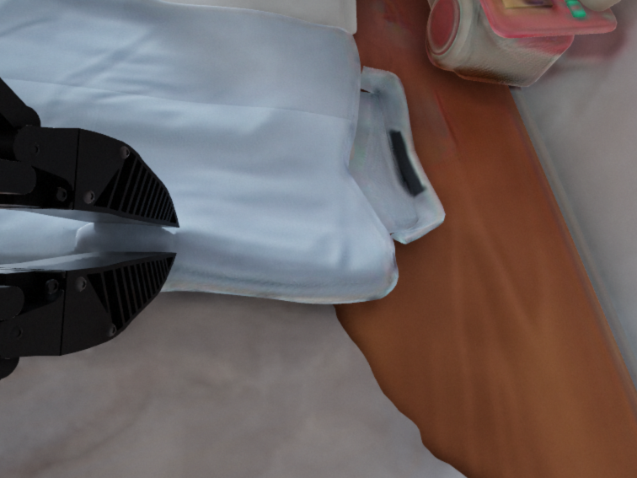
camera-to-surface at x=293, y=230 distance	22.5 cm
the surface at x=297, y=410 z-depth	23.4 cm
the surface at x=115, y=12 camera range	27.5 cm
